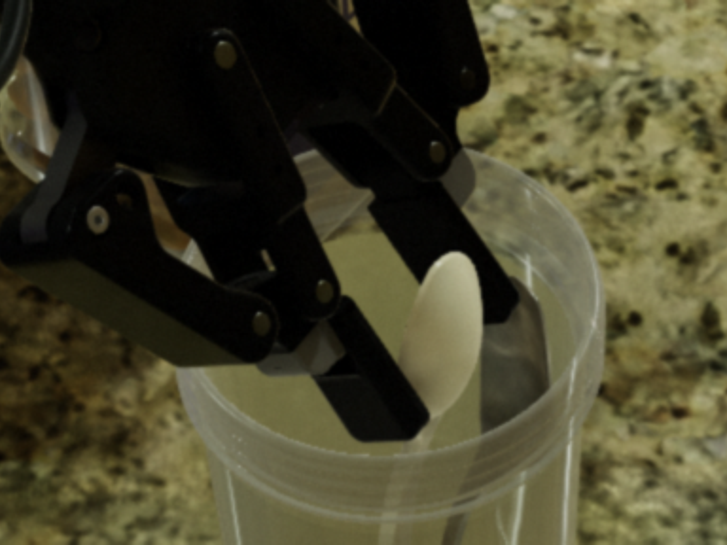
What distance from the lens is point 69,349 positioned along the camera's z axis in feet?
3.257

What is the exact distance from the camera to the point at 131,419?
0.974 m

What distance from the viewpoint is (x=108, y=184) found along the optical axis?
2.245 feet

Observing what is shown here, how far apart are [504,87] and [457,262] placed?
32.0 cm

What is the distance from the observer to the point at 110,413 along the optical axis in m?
0.976

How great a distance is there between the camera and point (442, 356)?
743mm

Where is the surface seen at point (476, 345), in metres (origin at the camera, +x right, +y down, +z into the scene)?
(0.025, 0.016, 0.753)

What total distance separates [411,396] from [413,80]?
0.240 ft

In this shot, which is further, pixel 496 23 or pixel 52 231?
pixel 496 23

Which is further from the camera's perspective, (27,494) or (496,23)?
(496,23)

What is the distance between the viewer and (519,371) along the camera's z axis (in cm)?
81.0

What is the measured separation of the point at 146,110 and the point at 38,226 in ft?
0.110

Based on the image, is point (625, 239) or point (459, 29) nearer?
point (459, 29)

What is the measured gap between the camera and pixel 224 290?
70.3 centimetres

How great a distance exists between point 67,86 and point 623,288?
33.4 cm

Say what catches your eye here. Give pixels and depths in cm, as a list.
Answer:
- white plastic spoon [434, 326]: 73.7 cm

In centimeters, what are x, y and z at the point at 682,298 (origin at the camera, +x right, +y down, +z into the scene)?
(9.5, 0.8, 99.6)

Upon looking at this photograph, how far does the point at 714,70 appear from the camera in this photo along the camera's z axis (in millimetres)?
1057
